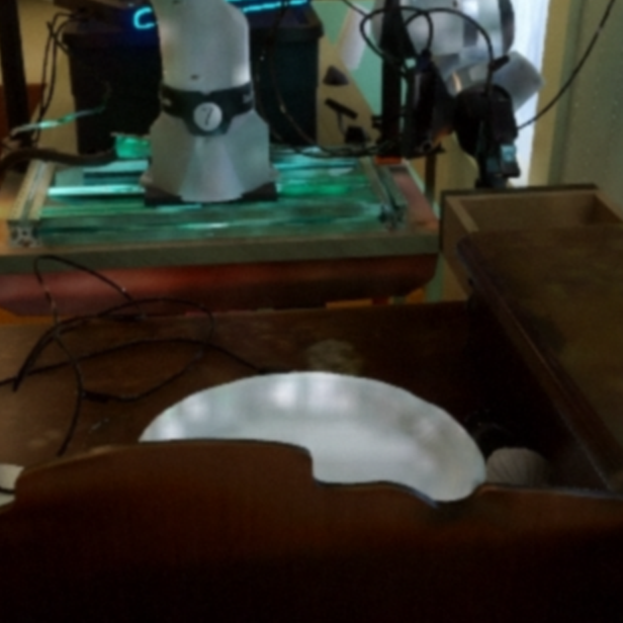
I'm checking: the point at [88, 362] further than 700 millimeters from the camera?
Yep.
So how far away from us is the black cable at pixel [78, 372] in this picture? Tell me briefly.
Depth: 796 millimeters.
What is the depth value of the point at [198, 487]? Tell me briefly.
569 millimeters or so.
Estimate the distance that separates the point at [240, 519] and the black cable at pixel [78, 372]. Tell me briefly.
Straight line: 266 millimeters.
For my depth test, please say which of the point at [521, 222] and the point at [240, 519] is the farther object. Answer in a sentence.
I'd go with the point at [521, 222].
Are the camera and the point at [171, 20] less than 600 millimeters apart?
Nope.
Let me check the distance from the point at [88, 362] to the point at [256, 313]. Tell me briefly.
Around 184 millimeters.
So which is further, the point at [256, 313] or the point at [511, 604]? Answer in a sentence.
The point at [256, 313], it's more distant.
